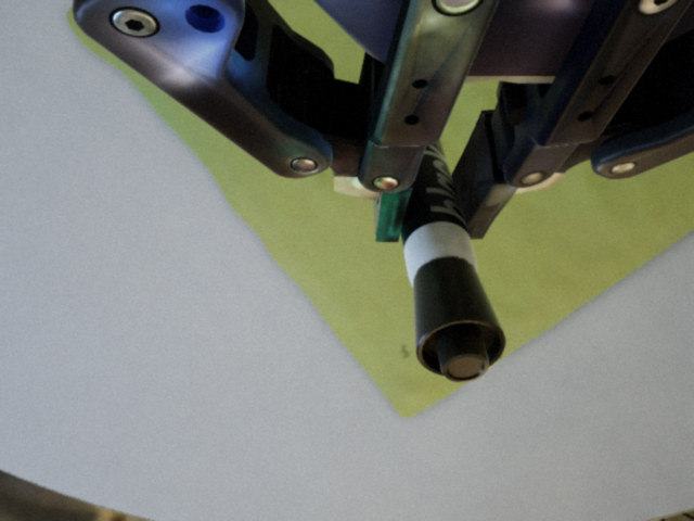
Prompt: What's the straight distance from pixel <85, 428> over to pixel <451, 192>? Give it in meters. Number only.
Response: 0.408

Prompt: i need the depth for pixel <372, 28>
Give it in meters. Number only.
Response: 0.083

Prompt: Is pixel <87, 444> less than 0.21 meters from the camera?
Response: No.

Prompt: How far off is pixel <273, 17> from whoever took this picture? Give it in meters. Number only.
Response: 0.109

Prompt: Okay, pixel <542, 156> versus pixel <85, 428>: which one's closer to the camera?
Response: pixel <542, 156>

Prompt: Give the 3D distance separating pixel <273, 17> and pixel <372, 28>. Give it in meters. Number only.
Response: 0.034

